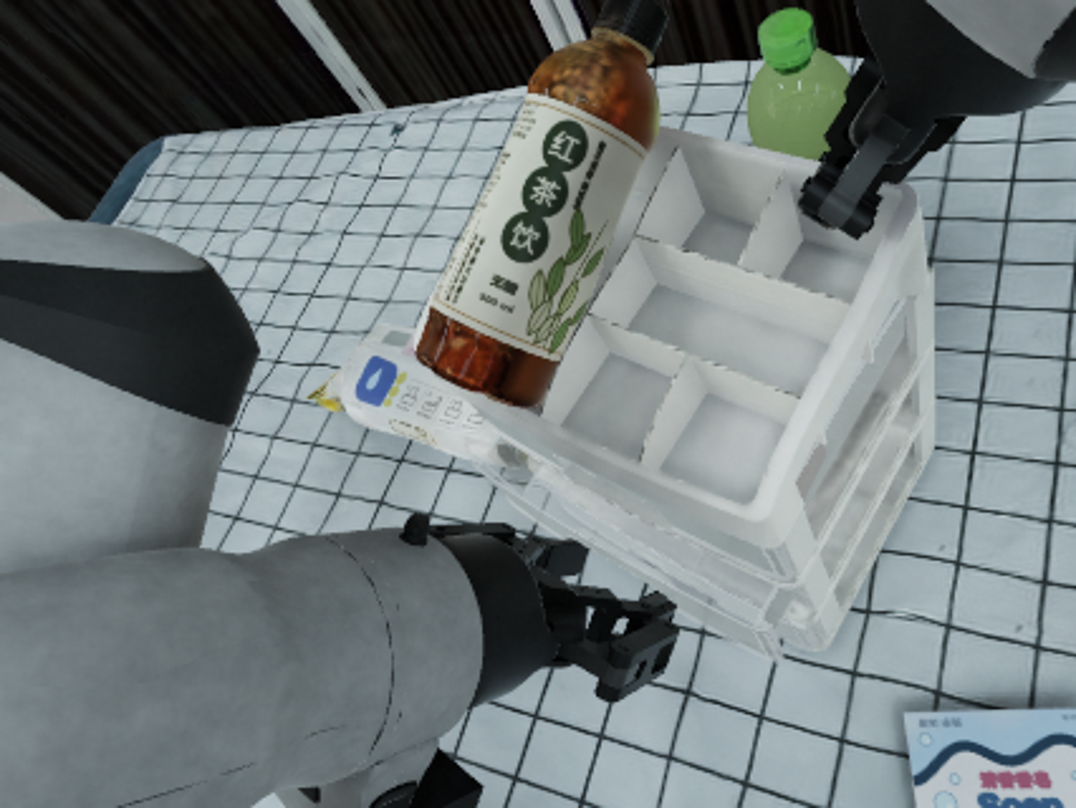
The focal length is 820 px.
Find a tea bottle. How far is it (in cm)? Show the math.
Position in the image: (582, 119)
Opposite edges: (470, 391), (628, 35)
Size in the image = sqrt((628 - 470)^2 + (391 - 35)^2) = 389 px
Physical size ≈ 17.5 cm
Depth = focal length * physical size / size in the image = 820 * 17.5 / 389 = 36.9 cm
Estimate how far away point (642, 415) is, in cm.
39.0
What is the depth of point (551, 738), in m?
0.52
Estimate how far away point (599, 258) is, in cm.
38.1
